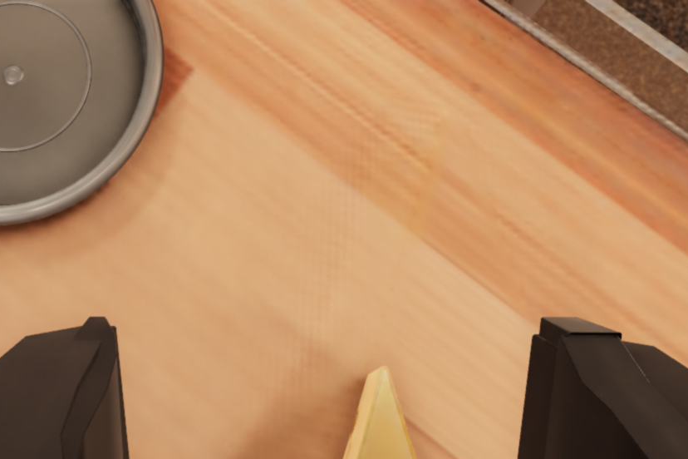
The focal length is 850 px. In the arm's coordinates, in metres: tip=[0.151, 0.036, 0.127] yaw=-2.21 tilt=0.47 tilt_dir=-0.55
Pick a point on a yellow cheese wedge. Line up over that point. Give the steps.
Yellow cheese wedge: at (376, 410)
Going straight down, the gripper lands at: (324, 394)
Error right in the image ≈ 0.007 m
Error up in the image ≈ -0.001 m
Image right, in the arm's axes = (cos(yaw), sin(yaw)) = (cos(-2.21), sin(-2.21)) = (-0.597, -0.803)
Image up, in the arm's axes = (-sin(yaw), cos(yaw)) = (0.803, -0.597)
Move = error right * image right + error up * image up = 0.007 * (-0.597, -0.803) + (-0.001) * (0.803, -0.597) = (-0.005, -0.005) m
Goal = tip + move = (0.151, 0.036) + (-0.005, -0.005) = (0.146, 0.031) m
Distance to move = sqrt((-0.005)^2 + (-0.005)^2) = 0.007 m
Lined up already (within 0.02 m)? 0.007 < 0.02, so yes
